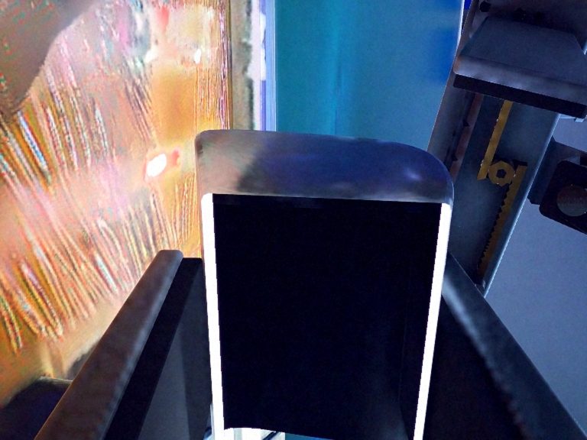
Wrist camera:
Say the depth of pixel x=326, y=362. Answer in cm. -> 10.6 centimetres.
Does pixel x=178, y=35 appear deeper in the image than pixel x=303, y=198? -> Yep
What is the distance between the camera and pixel x=51, y=373, in cm? -> Somewhere near 20.6 centimetres.
